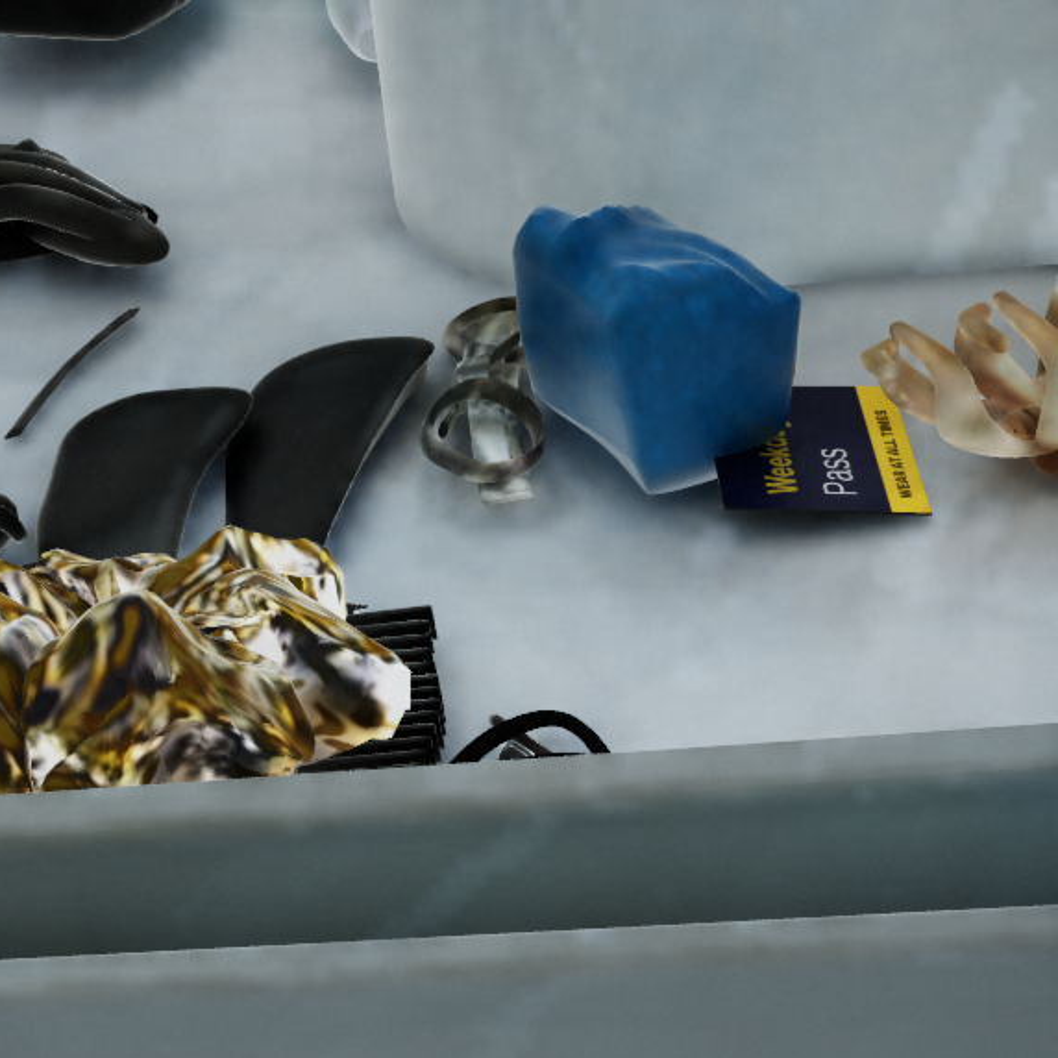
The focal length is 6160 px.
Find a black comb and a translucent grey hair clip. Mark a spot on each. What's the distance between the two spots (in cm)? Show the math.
Black comb: at (159, 450), depth ≈ 119.6 cm
Translucent grey hair clip: at (483, 357), depth ≈ 120.7 cm
Offset in the image plane ≈ 6.6 cm
Depth offset = 120.7 - 119.6 = 1.1 cm
Distance = √(offset in the image plane² + depth offset²) = √(6.6² + 1.1²) = 6.7 cm
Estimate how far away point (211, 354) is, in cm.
124.6
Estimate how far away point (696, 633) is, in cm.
112.6
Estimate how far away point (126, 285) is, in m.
1.277
